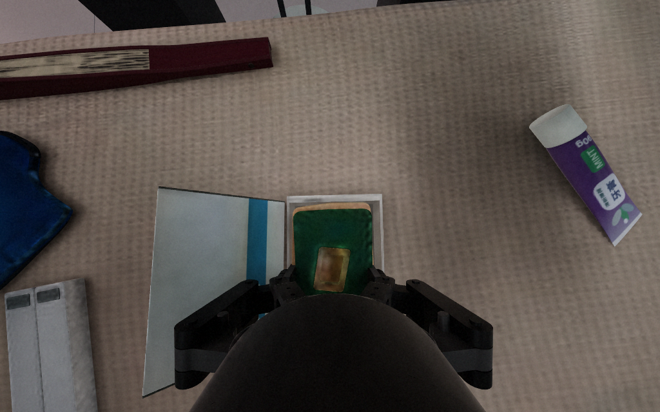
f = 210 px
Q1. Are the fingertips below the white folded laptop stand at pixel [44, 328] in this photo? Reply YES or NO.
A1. NO.

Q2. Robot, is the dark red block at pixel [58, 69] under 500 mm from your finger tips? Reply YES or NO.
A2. YES

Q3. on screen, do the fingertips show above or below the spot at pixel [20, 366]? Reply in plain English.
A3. The fingertips appear above the spot at pixel [20, 366] in the shot.

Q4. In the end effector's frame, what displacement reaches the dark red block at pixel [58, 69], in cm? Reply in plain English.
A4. In the end effector's own frame, reaching the dark red block at pixel [58, 69] takes a move of 29.3 cm left, 20.7 cm up and 4.5 cm forward.

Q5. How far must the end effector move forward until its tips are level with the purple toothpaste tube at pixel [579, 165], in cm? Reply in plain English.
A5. Projected onto the approach axis, the distance from the fingertips to the purple toothpaste tube at pixel [579, 165] comes to 3.2 cm.

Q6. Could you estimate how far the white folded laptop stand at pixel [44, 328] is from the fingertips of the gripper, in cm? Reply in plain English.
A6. The white folded laptop stand at pixel [44, 328] lies roughly 28.9 cm from the fingertips.

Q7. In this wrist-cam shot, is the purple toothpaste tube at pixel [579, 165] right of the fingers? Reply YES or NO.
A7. YES

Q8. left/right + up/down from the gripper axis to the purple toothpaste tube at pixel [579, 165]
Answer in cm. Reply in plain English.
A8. To line the gripper up with the purple toothpaste tube at pixel [579, 165] in its own frame, it should move 25.3 cm right and 10.2 cm up.

